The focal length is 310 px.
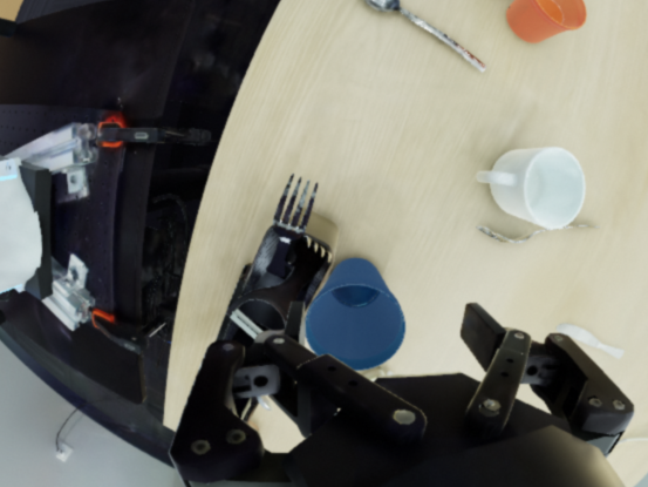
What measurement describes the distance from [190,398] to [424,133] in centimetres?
33.0

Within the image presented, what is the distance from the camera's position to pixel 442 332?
0.374 meters

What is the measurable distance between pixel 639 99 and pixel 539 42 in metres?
0.201

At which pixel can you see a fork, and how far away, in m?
(293,235), 0.241 m

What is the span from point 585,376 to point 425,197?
0.279 meters

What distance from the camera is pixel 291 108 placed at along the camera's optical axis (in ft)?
1.074

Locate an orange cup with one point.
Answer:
(537, 22)

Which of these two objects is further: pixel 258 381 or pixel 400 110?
pixel 400 110

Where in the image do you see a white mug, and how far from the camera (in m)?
(526, 173), 0.233 m

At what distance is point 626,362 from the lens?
0.355 m

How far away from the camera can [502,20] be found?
10.65 inches

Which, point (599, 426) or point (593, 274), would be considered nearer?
point (599, 426)

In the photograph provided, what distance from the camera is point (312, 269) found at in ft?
0.985

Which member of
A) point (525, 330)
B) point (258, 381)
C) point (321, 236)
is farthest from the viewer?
point (525, 330)

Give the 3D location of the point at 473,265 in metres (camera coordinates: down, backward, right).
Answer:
(0.026, -0.349, 0.182)

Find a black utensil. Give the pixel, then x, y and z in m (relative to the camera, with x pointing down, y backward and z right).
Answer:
(271, 295), at (0.045, -0.268, -0.046)

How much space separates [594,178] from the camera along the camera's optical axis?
302 millimetres

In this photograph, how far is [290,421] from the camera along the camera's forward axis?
17.16 inches

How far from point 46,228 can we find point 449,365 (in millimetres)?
566

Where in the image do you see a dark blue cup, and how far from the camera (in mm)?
[372, 335], 304 mm

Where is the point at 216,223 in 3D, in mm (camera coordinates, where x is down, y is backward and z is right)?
(-25, -368, -132)

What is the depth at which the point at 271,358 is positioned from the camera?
4.15 inches
